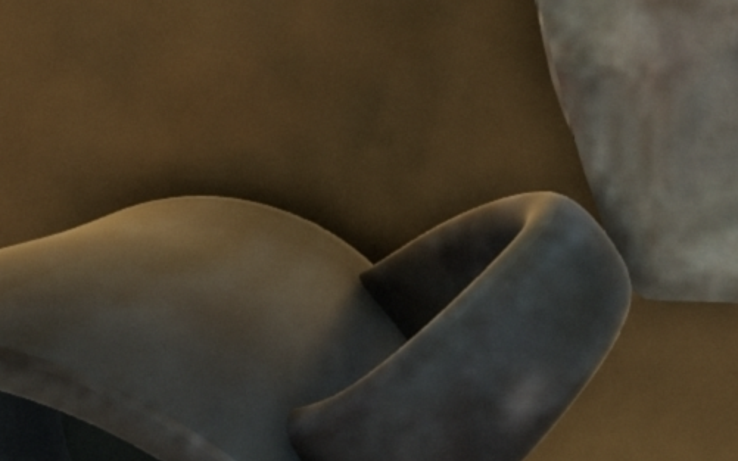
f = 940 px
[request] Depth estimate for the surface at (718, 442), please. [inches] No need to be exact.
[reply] 6 in
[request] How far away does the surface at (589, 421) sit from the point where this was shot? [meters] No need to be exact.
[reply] 0.16 m
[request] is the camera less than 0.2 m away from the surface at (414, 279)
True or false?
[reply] true
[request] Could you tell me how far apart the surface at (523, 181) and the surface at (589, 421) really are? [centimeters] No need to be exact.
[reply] 4 cm
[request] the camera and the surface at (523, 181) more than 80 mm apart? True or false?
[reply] true
